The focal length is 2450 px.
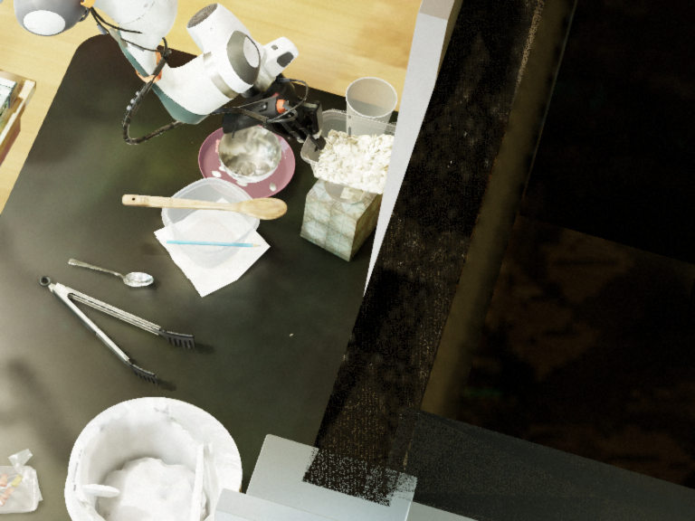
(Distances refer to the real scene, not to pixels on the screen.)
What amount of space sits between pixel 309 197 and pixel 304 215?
0.193 feet

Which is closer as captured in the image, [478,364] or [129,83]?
[129,83]

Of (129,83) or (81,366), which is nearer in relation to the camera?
(81,366)

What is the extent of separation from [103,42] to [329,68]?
1.043 meters

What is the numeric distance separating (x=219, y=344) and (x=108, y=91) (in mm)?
623

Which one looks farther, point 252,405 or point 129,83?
point 129,83

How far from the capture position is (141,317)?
14.730ft

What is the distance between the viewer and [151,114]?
477.1cm

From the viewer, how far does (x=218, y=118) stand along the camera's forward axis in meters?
4.782

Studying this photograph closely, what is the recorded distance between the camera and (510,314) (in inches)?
214.41

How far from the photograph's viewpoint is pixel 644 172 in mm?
5380

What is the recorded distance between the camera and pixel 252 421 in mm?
4385

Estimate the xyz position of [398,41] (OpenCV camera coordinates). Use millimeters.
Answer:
(123, -526, 5881)

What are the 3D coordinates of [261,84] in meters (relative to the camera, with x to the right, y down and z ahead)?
(-0.154, -0.314, 4.382)

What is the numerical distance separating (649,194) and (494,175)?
2.848 meters

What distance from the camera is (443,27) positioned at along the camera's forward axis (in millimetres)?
3093

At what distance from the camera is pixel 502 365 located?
5.363 meters
